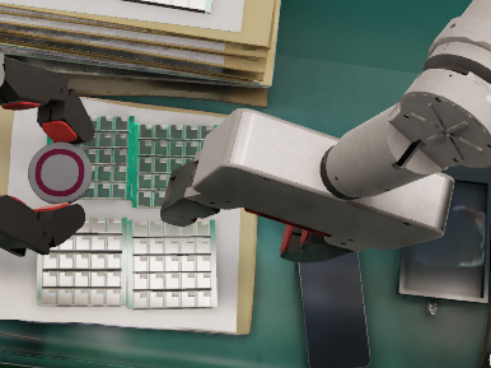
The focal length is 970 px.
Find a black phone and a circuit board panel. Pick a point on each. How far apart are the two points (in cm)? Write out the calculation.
Black phone: pixel (346, 349), depth ≈ 112.1 cm
Circuit board panel: pixel (112, 288), depth ≈ 112.1 cm
Gap across the image ≈ 28.1 cm
Depth gap = 112.1 − 112.1 = 0.0 cm
Distance = √(gap across the image² + depth gap²) = √(28.1² + 0.0²) = 28.1 cm
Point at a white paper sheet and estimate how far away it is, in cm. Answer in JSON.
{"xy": [20, 302], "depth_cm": 111.2}
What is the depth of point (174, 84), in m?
1.184
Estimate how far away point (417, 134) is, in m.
0.561
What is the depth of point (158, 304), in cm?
111.6
